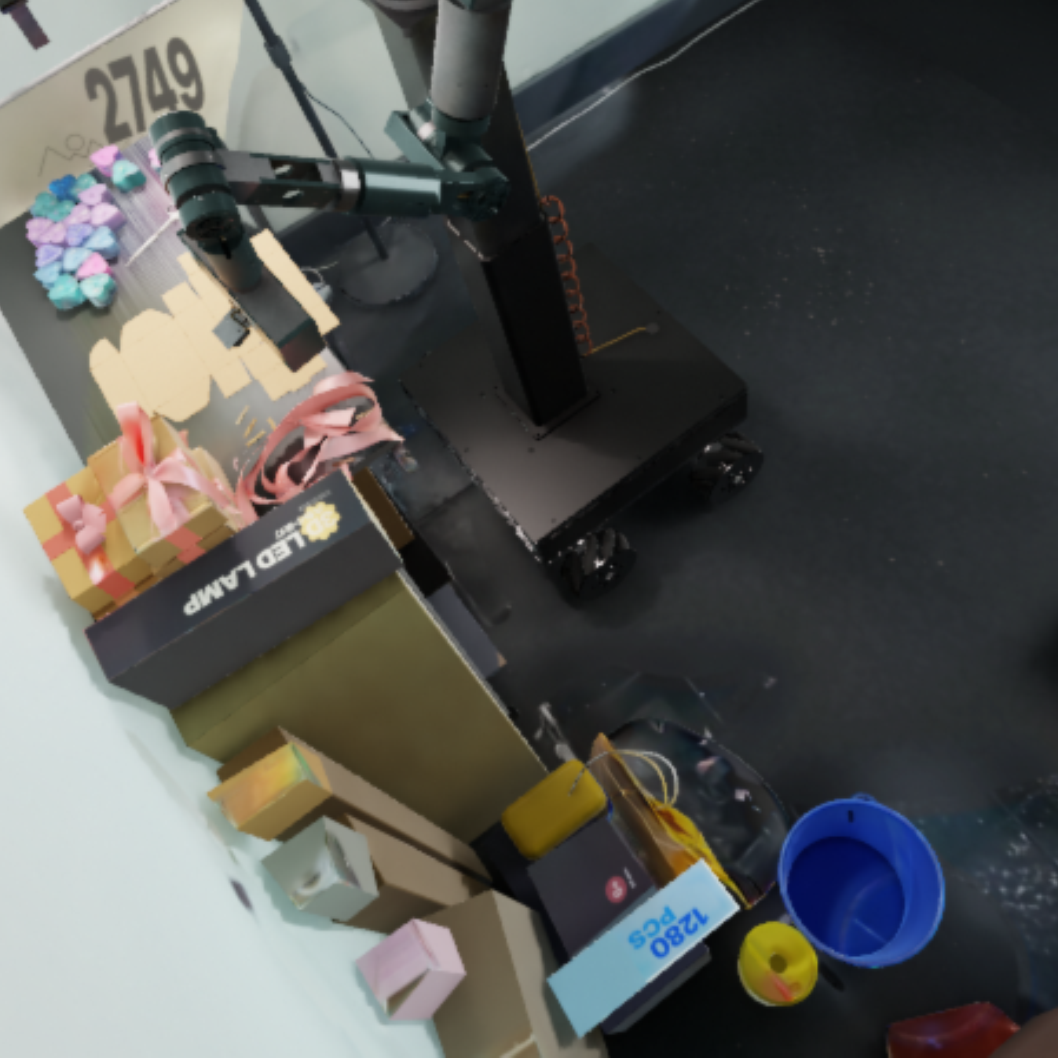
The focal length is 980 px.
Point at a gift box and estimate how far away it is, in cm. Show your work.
Pixel: (159, 481)
Edges: (115, 440), (195, 542)
Size in the image = √((195 - 115)² + (542 - 440)²) = 130 px
True size ≈ 13.7 cm
Distance = focal length · true size / size in the image = 980 · 13.7 / 130 = 103.3 cm
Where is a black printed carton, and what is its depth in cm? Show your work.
Pixel: (326, 566)
Edges: (107, 680), (374, 515)
Size in the image = √((374 - 107)² + (680 - 515)²) = 314 px
True size ≈ 30.4 cm
Distance = focal length · true size / size in the image = 980 · 30.4 / 314 = 94.9 cm
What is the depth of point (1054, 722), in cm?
186.7
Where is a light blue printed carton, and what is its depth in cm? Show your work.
Pixel: (677, 903)
Edges: (563, 1009), (720, 883)
Size in the image = √((720 - 563)² + (1009 - 883)²) = 201 px
True size ≈ 27.2 cm
Distance = focal length · true size / size in the image = 980 · 27.2 / 201 = 132.6 cm
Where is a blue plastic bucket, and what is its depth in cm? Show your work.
Pixel: (887, 915)
Edges: (791, 917), (930, 848)
Size in the image = √((930 - 791)² + (917 - 848)²) = 155 px
True size ≈ 25.3 cm
Distance = focal length · true size / size in the image = 980 · 25.3 / 155 = 160.0 cm
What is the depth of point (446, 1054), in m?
1.19
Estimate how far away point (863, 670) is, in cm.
198.1
